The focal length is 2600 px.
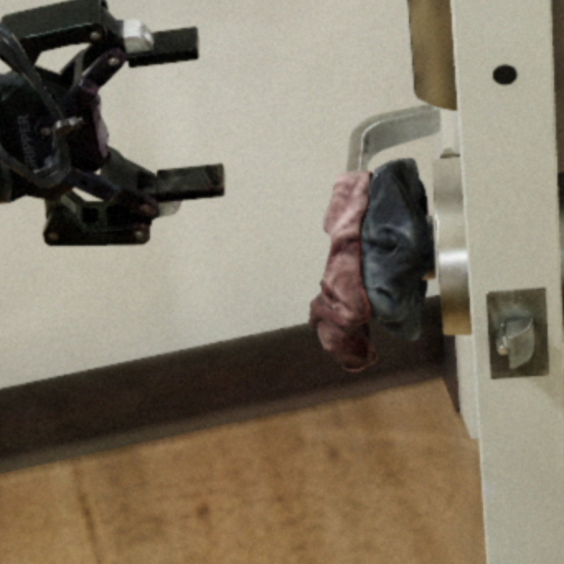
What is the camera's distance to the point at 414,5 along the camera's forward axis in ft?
3.958

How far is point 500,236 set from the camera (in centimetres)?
123.9

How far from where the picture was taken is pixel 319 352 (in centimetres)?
262.1

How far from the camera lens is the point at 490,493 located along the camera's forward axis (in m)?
1.351

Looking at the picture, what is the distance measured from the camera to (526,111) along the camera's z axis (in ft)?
3.905

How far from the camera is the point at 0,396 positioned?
256.6cm

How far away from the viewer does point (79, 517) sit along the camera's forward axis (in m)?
2.565

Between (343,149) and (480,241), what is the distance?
123.6 centimetres

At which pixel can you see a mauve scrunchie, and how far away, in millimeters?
[343,329], 1320 millimeters

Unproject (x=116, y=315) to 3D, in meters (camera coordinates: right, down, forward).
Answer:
(-0.161, 0.033, 2.539)

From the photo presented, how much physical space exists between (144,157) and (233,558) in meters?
0.396

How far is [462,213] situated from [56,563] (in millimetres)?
1302

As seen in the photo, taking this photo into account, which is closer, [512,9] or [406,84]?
[512,9]

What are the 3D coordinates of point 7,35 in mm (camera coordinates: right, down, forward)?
(-135, -121, 1276)

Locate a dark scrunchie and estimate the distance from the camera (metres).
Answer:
(398, 187), 1.301 metres

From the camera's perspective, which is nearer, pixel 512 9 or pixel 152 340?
pixel 512 9

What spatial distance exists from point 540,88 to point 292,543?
4.518 feet

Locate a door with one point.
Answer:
[541, 98]

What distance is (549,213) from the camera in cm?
122.9
